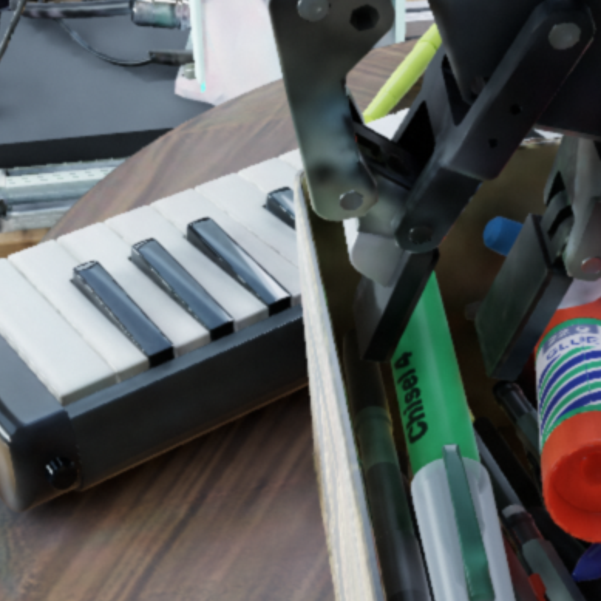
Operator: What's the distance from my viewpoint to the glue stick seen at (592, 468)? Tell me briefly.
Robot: Around 12.0 inches.
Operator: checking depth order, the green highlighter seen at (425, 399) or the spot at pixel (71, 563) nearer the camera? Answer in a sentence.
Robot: I'd say the green highlighter seen at (425, 399).
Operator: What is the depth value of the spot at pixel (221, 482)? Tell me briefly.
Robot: Estimated at 16.2 inches.
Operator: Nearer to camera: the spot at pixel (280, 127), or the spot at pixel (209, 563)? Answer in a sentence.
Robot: The spot at pixel (209, 563) is closer to the camera.
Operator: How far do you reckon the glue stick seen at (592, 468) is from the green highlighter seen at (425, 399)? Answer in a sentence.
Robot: It comes to 1.7 inches.
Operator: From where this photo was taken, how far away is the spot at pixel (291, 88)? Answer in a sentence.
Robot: It's roughly 9.9 inches from the lens.
